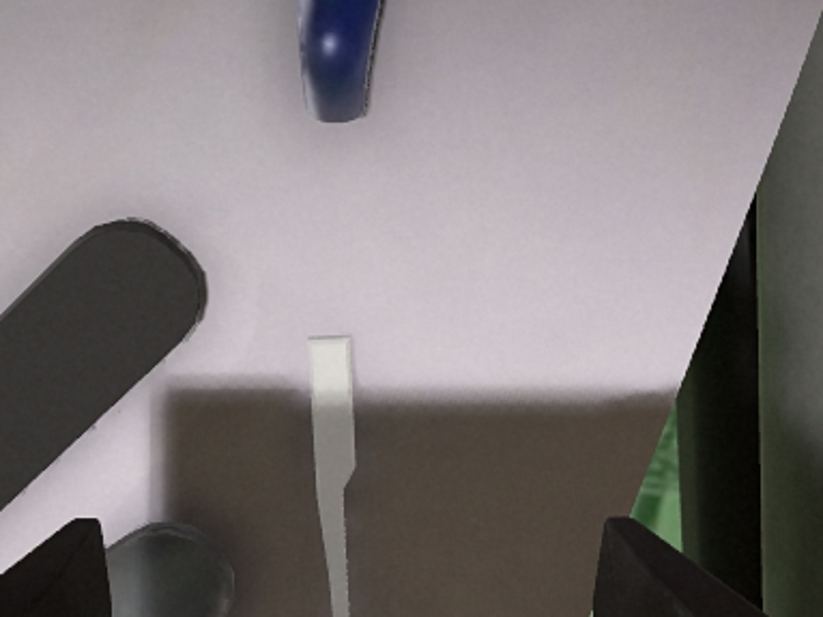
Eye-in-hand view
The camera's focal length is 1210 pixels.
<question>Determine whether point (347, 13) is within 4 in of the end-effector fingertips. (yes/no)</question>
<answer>yes</answer>
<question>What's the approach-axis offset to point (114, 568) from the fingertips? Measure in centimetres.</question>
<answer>Approximately 4.1 cm.</answer>
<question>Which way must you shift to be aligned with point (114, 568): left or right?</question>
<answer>Pretty sure it's left.</answer>
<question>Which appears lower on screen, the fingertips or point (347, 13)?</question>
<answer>The fingertips are lower in the photo.</answer>
